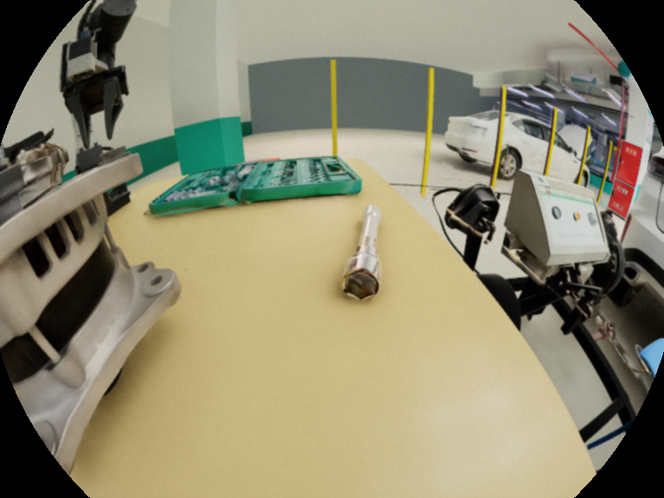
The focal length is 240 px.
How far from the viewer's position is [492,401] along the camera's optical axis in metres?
0.100

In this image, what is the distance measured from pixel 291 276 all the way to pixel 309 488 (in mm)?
167

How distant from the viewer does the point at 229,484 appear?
2.67 inches

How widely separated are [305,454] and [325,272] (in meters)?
0.152

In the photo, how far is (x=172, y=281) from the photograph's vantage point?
12.4 centimetres

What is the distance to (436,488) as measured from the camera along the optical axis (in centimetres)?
6.5

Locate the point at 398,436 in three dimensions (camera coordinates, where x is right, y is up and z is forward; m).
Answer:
(0.034, -0.096, 0.094)

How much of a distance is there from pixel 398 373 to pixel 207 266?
0.666ft

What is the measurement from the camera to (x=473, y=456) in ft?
0.244

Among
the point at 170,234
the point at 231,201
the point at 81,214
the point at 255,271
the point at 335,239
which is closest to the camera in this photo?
the point at 81,214

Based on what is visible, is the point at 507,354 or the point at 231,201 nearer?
the point at 507,354

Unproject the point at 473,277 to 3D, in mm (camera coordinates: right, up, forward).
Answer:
(135, -28, 200)

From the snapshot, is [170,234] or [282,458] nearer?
[282,458]

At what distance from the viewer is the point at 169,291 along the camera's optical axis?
12.0 cm

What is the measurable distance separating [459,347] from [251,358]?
0.457 feet

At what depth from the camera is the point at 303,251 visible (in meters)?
0.248

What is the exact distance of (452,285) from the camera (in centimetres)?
19.3
